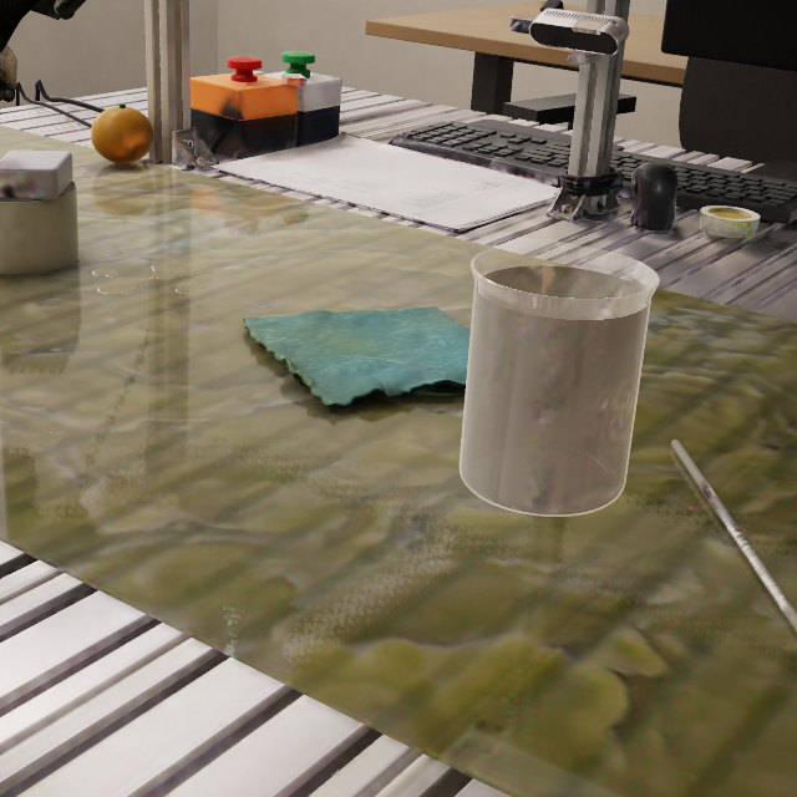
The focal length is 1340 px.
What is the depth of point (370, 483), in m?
0.708
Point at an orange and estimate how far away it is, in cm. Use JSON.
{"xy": [116, 136], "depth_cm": 130.0}
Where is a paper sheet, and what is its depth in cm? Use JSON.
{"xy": [410, 174], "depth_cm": 134.9}
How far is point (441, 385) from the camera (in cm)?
82.9
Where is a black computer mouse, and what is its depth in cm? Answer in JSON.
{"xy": [661, 187], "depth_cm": 119.7}
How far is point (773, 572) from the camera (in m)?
0.646
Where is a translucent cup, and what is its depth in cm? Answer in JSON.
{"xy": [538, 390], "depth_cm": 65.3}
